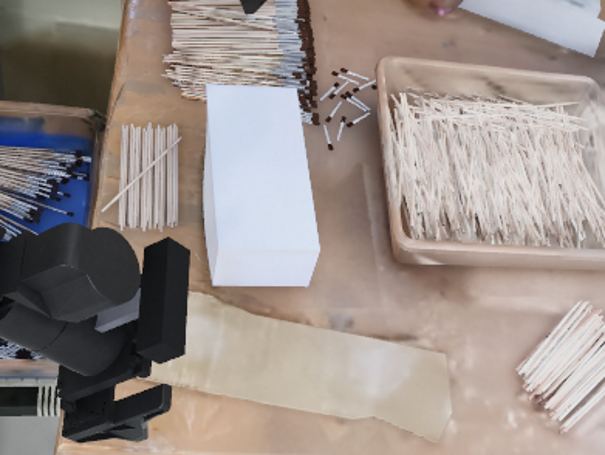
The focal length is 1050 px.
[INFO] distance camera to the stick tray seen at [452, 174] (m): 1.36
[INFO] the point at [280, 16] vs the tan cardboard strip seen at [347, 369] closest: tan cardboard strip seen at [347, 369]
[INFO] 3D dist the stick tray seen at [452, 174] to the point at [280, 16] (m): 0.33
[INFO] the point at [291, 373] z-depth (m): 1.19
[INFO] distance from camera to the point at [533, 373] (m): 1.23
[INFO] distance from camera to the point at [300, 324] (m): 1.23
